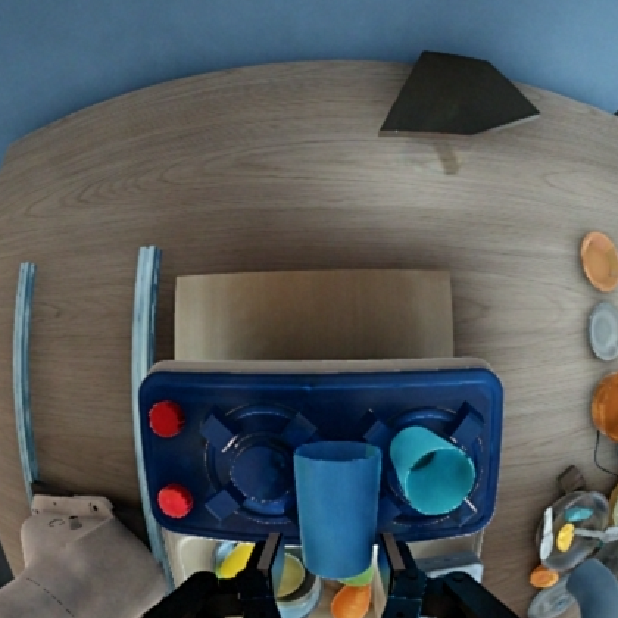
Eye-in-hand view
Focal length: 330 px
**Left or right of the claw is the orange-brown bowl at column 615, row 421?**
right

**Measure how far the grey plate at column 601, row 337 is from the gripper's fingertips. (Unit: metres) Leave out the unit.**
0.374

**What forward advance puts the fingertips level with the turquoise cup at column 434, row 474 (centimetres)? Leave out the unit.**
0.8

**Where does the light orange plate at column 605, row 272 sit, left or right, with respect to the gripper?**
right

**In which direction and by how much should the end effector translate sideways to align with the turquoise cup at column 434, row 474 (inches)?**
2.1 right

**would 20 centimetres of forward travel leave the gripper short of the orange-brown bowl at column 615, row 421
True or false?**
False

